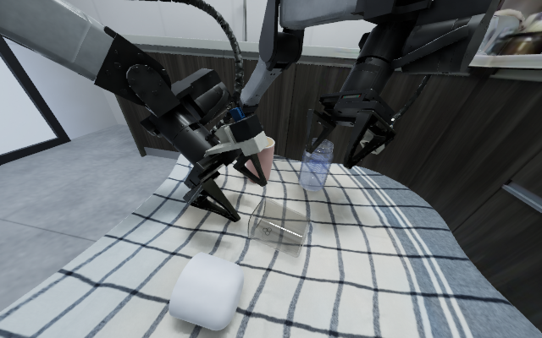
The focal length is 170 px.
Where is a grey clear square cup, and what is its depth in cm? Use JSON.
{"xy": [273, 223], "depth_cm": 26.0}
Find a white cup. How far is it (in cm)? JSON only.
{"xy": [201, 282], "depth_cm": 18.1}
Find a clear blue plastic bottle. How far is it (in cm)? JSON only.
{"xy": [313, 166], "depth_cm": 37.6}
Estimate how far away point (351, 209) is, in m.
0.380
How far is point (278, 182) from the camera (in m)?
0.442
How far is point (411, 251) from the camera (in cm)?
29.9
